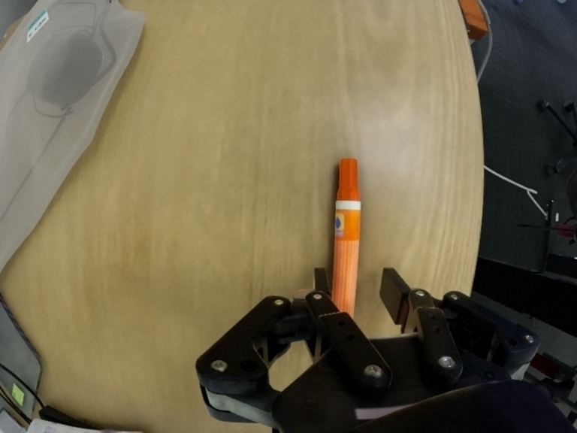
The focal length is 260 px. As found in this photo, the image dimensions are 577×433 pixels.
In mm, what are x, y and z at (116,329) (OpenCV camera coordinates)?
(-156, 102, 185)

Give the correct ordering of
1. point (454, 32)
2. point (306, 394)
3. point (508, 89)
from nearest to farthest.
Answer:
point (306, 394) → point (454, 32) → point (508, 89)

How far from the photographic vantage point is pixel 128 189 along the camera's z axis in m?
0.181

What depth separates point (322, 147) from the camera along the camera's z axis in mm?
176

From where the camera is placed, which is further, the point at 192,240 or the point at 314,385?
the point at 192,240

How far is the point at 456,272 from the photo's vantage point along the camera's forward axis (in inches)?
6.88

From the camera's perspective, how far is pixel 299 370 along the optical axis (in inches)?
7.10

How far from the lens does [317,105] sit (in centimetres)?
17.5

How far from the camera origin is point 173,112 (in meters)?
0.178

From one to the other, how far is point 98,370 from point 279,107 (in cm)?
30.6

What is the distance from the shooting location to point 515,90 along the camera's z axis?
84.0 centimetres

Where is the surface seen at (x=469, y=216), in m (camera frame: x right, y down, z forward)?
(0.145, 0.000, 0.173)

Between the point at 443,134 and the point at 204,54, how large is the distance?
0.659ft

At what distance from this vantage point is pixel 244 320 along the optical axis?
0.099 metres

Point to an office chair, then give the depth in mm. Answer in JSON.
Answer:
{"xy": [554, 170], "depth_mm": 779}

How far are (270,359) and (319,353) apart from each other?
2.4cm

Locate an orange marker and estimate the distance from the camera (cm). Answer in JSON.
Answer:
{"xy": [342, 233], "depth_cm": 16.1}

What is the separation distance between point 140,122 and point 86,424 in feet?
1.233

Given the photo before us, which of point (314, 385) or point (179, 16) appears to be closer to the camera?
point (314, 385)
